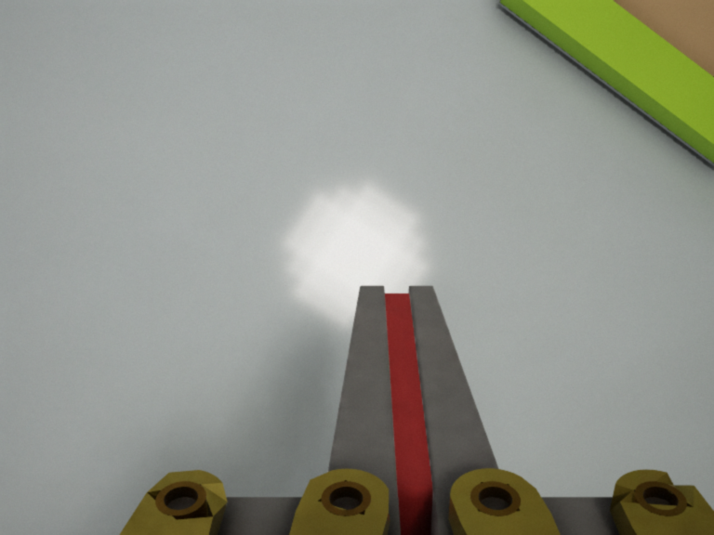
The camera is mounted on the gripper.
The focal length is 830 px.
gripper line to the spot at (416, 75), vertical (wrist cam): Up by 1.9 cm
tool tip to the spot at (653, 230) along axis: 12.5 cm
claw tip to the spot at (72, 344) distance: 14.8 cm
lateral correction for the spot at (653, 230): Right
the spot at (416, 75) side relative to gripper (left/right): Right
